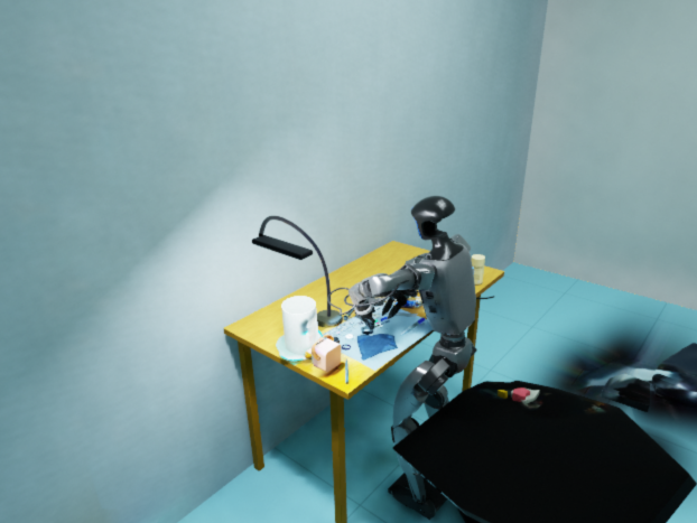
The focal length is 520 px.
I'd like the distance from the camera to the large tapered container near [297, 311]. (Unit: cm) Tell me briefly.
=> About 187 centimetres from the camera.
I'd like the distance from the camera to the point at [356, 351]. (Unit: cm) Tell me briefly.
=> About 184 centimetres from the camera.
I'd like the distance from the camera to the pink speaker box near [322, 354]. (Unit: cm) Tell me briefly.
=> About 170 centimetres from the camera.
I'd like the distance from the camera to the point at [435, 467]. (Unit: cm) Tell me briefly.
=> About 174 centimetres from the camera.
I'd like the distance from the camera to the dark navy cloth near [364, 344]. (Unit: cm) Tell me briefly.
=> About 187 centimetres from the camera.
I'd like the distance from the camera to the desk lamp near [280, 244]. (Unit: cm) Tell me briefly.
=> About 144 centimetres from the camera.
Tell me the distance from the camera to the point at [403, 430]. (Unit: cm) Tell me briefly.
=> About 199 centimetres from the camera.
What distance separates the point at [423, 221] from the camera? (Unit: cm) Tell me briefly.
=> 173 centimetres, roughly.
